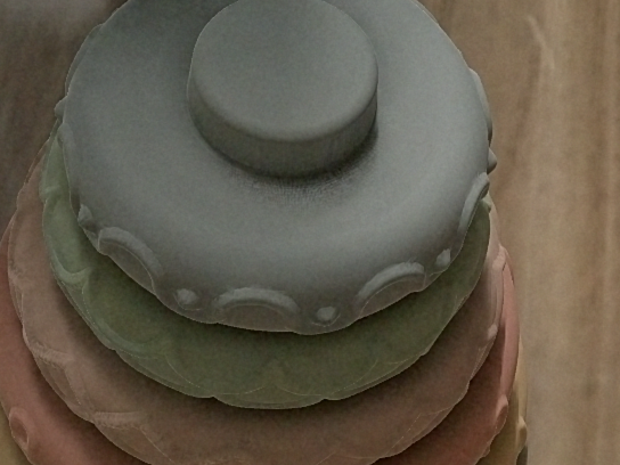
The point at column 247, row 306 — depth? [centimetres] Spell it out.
thirty-three centimetres
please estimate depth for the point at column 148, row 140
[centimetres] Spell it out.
thirty-four centimetres
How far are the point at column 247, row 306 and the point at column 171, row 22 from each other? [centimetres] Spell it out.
four centimetres
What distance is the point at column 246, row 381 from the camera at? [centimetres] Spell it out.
thirty-five centimetres
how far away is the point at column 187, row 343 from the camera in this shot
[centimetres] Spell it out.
thirty-four centimetres
